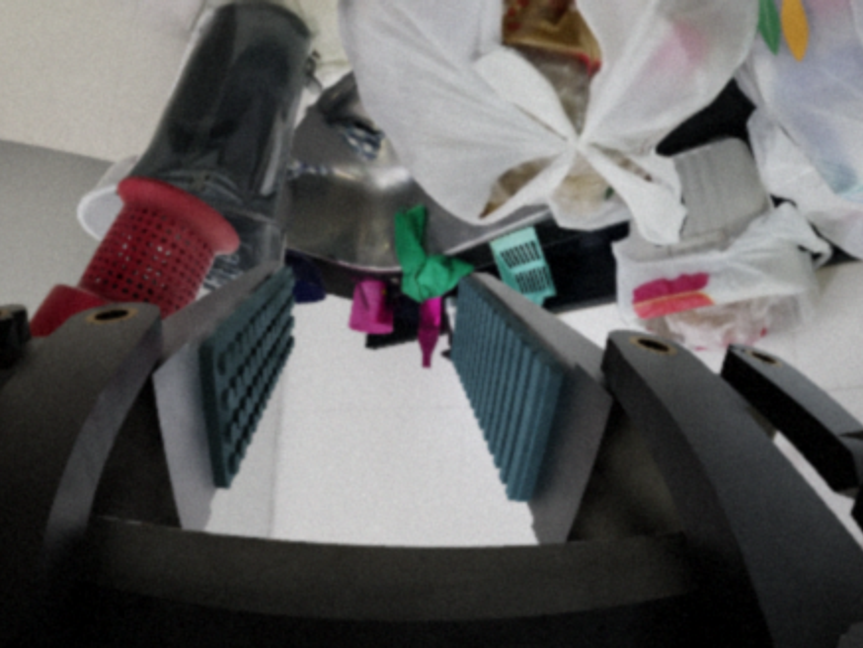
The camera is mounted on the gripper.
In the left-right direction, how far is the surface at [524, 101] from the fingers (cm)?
right 5.9
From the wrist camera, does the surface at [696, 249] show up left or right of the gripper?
right
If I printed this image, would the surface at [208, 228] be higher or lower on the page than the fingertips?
higher
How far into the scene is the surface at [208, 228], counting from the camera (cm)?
20.0
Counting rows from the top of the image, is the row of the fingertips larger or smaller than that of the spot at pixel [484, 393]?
smaller
